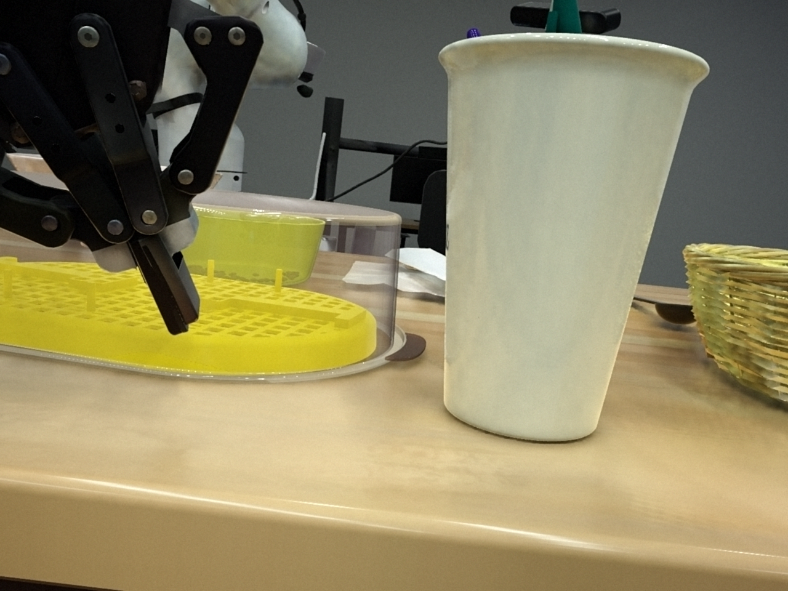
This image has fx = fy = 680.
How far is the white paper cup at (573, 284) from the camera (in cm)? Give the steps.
True span: about 13.4 cm
Edges: (573, 34), (573, 439)
Span in pixels = 439 - 34 = 405 px
Distance = focal length * true span / span in pixels = 680 * 13.4 / 405 = 22.5 cm
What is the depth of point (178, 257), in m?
0.259
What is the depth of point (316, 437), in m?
0.222
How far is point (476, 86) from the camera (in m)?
0.224
